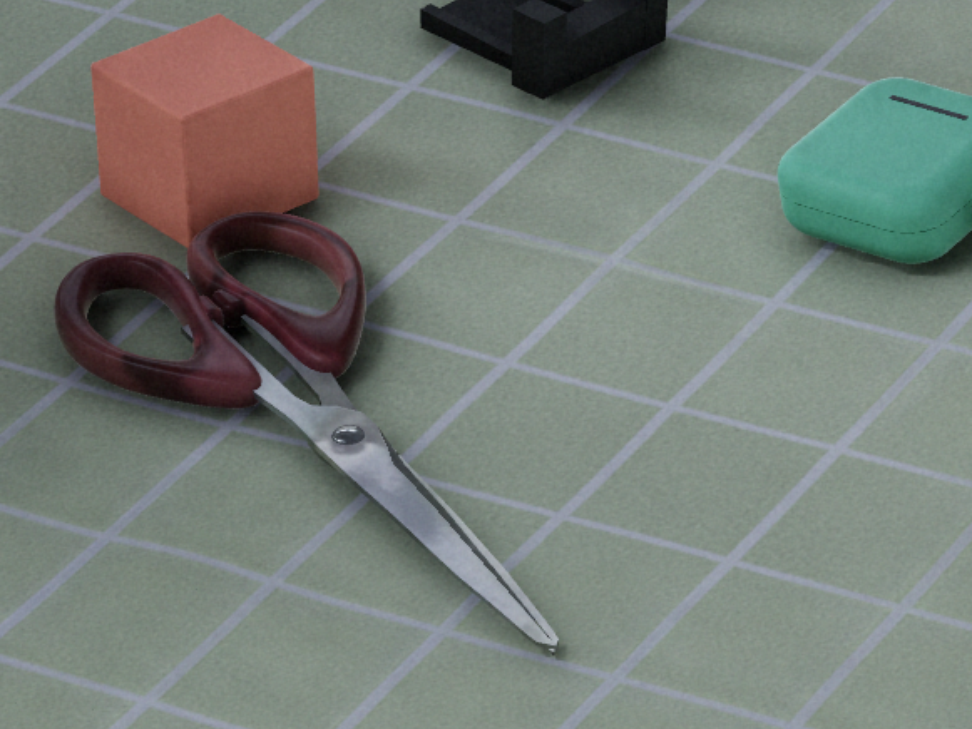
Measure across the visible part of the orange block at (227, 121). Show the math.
Physical span: about 5.2 cm
Opposite edges: (98, 168), (314, 90)
Apparent span = sqrt((314 - 98)^2 + (168 - 90)^2) = 230 px
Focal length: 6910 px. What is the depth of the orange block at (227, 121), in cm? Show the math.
Distance from the camera = focal length * physical span / apparent span = 6910 * 5.2 / 230 = 156.2 cm
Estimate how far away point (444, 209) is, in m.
1.505
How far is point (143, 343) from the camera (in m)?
1.458
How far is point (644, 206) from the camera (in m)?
1.505
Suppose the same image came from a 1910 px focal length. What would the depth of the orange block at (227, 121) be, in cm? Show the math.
Distance from the camera = focal length * physical span / apparent span = 1910 * 5.2 / 230 = 43.2 cm
